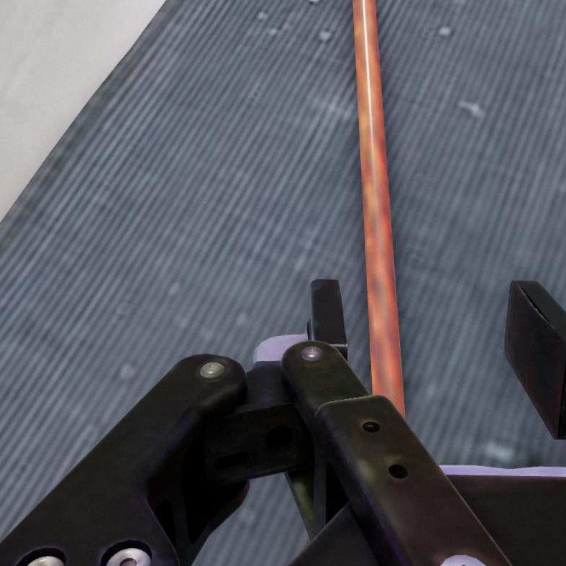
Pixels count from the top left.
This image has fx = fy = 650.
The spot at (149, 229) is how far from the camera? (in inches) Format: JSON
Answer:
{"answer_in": 8.5}
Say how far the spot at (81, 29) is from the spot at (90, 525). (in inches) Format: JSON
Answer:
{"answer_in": 8.7}
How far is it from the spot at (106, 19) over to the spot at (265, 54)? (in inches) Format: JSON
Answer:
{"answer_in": 2.7}
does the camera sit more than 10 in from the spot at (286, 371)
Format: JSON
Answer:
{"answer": false}
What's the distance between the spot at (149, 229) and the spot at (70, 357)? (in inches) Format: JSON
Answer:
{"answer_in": 1.9}
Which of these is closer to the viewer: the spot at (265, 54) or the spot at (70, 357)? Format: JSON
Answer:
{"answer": "spot at (70, 357)"}
